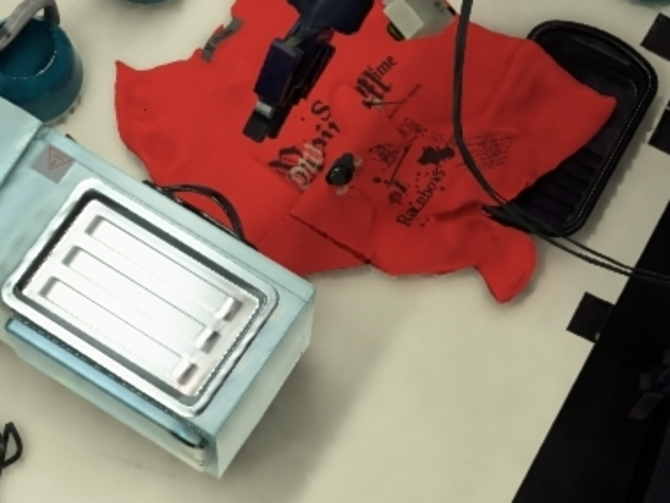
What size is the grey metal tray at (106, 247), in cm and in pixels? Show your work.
Physical span ≈ 22.9 cm
Opposite edges: (42, 232), (240, 359)
Apparent span = sqrt((240 - 42)^2 + (359 - 232)^2) = 235 px
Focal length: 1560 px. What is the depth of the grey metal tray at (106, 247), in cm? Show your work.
Depth = focal length * physical span / apparent span = 1560 * 22.9 / 235 = 152.0 cm
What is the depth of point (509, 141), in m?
1.71
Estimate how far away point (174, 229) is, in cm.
149.5
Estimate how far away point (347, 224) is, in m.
1.69
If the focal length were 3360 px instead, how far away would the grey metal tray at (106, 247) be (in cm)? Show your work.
Depth = focal length * physical span / apparent span = 3360 * 22.9 / 235 = 327.4 cm
